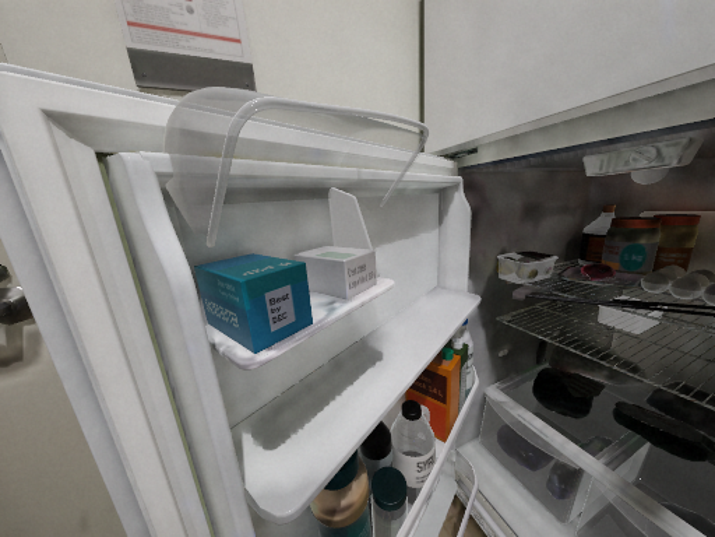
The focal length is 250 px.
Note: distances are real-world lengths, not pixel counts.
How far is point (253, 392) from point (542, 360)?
46.59 inches

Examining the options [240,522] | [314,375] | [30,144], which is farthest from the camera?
[314,375]

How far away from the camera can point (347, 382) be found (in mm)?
367

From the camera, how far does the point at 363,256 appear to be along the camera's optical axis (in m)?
0.288

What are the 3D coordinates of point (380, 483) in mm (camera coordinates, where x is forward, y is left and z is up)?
(415, -38, -351)

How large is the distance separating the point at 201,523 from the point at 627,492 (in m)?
0.910

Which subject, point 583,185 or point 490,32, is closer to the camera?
point 490,32

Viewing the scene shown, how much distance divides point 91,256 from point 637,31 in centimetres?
61.6

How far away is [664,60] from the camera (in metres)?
0.299

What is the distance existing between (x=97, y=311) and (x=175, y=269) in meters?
0.068

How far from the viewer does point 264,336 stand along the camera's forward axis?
0.196m

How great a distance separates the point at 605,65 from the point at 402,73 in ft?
1.590

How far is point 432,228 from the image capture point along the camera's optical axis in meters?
0.636

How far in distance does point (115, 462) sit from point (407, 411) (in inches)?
16.04

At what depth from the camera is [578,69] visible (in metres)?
0.371

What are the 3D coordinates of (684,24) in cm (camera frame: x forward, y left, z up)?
(28.2, -36.4, 27.1)

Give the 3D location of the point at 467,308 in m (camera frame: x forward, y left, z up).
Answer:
(0.583, -0.252, -0.091)

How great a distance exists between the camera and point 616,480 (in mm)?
627

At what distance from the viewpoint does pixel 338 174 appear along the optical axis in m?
0.301

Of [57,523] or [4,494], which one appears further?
[57,523]

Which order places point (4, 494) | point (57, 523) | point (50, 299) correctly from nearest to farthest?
point (50, 299)
point (4, 494)
point (57, 523)

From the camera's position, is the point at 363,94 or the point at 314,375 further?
the point at 363,94

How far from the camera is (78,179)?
6.59 inches
